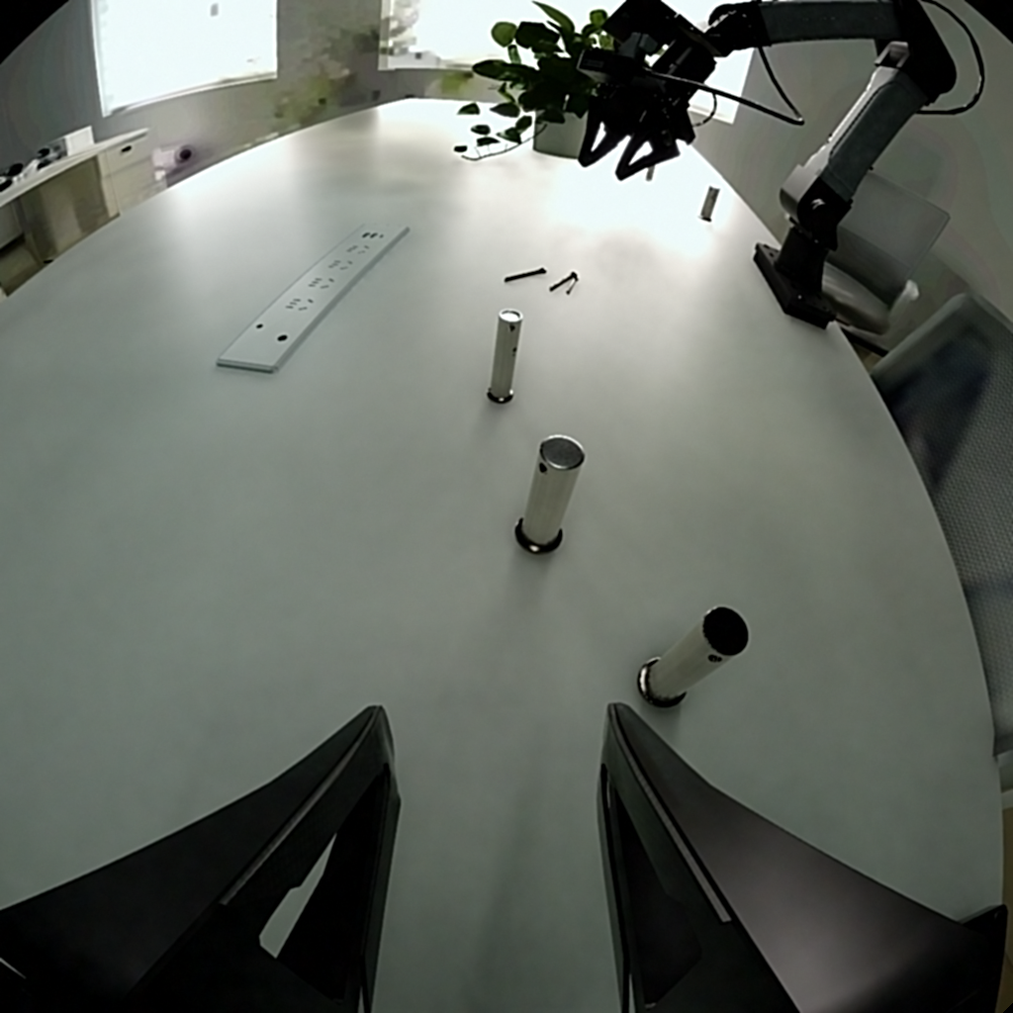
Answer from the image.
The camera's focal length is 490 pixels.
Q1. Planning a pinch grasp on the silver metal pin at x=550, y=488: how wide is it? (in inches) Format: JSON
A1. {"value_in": 0.7}

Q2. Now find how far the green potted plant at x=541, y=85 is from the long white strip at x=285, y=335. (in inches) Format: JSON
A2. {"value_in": 32.0}

